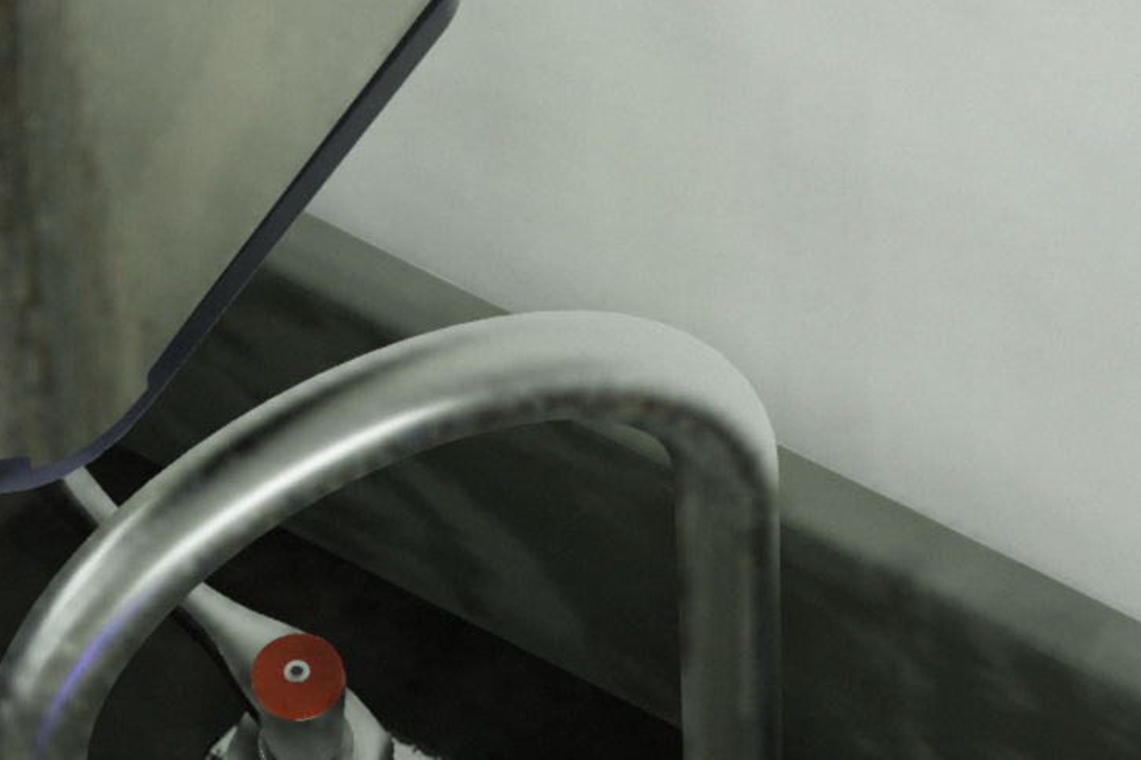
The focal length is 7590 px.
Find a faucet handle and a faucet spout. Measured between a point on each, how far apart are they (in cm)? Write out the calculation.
Faucet handle: at (257, 651), depth ≈ 148.3 cm
Faucet spout: at (307, 418), depth ≈ 123.7 cm
Difference in the image plane ≈ 6.0 cm
Depth difference = 148.3 - 123.7 = 24.6 cm
Distance = √(difference in the image plane² + depth difference²) = √(6.0² + 24.6²) = 25.3 cm
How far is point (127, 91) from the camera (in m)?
1.15
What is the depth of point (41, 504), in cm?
158.0
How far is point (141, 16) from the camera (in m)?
1.14
